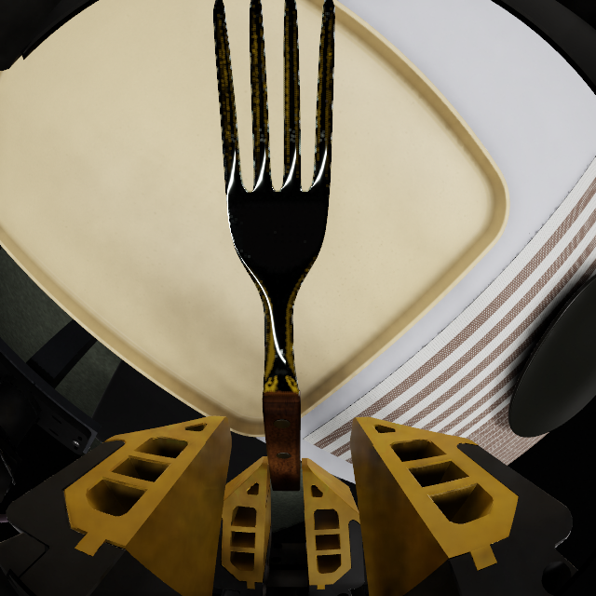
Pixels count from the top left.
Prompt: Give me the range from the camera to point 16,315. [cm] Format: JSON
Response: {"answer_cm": 98.6}

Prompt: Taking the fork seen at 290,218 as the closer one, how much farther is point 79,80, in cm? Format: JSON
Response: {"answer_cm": 4.7}

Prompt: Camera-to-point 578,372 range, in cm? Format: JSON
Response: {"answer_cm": 21.4}

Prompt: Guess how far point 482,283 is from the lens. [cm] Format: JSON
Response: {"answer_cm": 18.1}

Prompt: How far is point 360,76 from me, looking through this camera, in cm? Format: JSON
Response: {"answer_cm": 12.5}

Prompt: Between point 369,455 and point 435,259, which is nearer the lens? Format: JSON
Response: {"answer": "point 369,455"}

